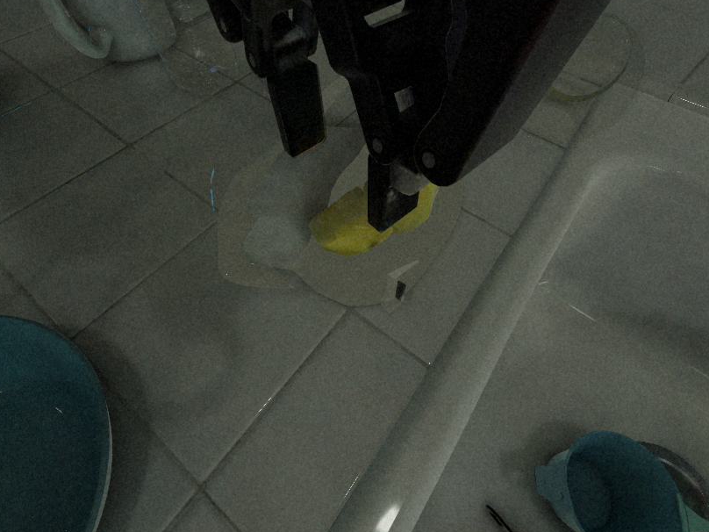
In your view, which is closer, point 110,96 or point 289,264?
point 289,264

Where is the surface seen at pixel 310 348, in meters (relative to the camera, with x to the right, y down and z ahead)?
(-0.025, 0.046, 0.189)

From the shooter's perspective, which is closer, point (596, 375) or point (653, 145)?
point (653, 145)

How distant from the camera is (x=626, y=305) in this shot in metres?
0.38

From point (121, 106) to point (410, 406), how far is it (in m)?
0.33

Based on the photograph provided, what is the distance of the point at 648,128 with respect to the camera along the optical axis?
0.930 ft

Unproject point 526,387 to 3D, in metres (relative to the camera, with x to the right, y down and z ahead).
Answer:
(0.192, 0.135, 0.372)

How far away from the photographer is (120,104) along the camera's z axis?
28.7 cm

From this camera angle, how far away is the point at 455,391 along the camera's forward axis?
175mm

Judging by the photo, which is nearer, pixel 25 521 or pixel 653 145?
pixel 25 521

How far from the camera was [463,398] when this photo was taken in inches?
6.84

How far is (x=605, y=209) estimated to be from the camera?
0.31 m

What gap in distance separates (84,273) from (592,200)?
0.41 meters

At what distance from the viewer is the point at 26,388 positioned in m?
0.17

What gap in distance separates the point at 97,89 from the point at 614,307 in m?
0.58

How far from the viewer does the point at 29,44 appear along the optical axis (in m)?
0.33
